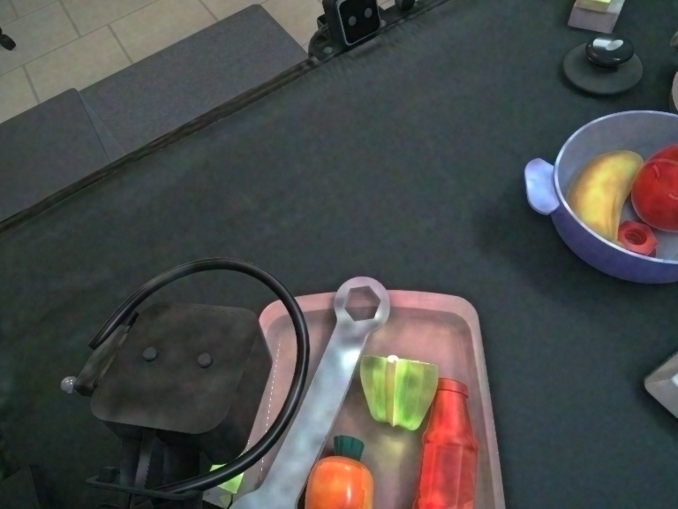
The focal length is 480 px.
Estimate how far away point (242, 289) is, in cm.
36.3
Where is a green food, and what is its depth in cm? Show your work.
Location: (385, 384)
Edge pixels: (361, 383), (432, 399)
Apparent size = √((432 - 361)² + (399 - 383)²) = 73 px
Physical size ≈ 4.2 cm
Distance = focal length · physical size / apparent size = 480 · 4.2 / 73 = 27.6 cm
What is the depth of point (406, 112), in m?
0.428
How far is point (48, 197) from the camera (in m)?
0.435
